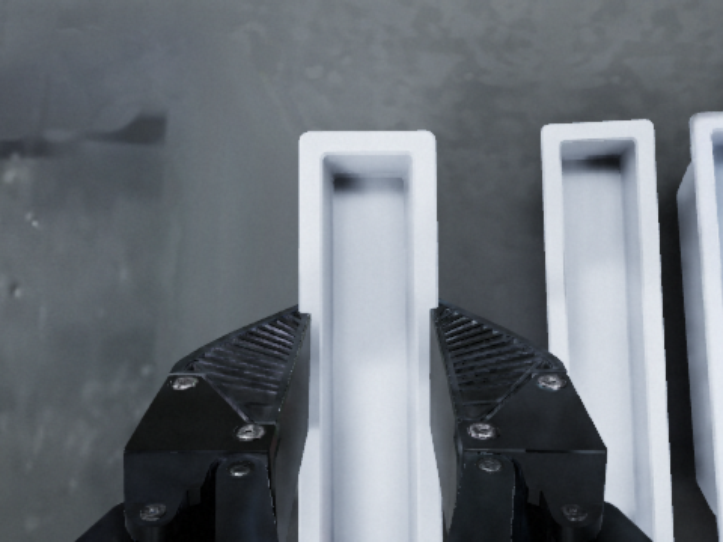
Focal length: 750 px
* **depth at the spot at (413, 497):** 0.188 metres
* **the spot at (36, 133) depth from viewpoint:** 0.301 metres
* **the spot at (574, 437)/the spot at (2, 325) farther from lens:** the spot at (2, 325)
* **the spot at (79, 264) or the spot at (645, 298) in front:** the spot at (645, 298)
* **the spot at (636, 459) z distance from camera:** 0.238 metres
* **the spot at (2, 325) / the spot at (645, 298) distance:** 0.238 metres
